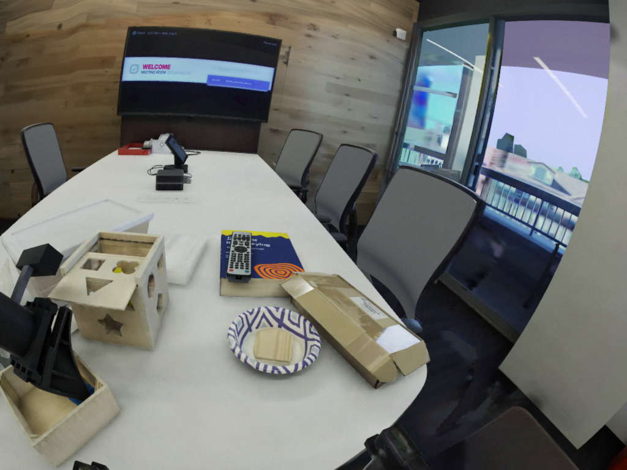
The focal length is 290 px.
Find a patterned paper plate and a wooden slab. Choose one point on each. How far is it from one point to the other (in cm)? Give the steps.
Patterned paper plate: pixel (307, 351), depth ~ 44.3 cm
Wooden slab: pixel (280, 341), depth ~ 46.2 cm
Gap in the image plane ~ 4.7 cm
Depth gap = 46.2 - 44.3 = 1.9 cm
Total distance = sqrt(gap in the image plane**2 + depth gap**2) = sqrt(4.7**2 + 1.9**2) = 5.1 cm
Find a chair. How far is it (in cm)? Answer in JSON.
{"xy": [409, 229], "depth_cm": 102.5}
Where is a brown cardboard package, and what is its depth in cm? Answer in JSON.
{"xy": [340, 322], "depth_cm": 44.8}
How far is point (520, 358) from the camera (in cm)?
128.8
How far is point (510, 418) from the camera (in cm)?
21.0
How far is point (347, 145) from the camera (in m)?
1.649
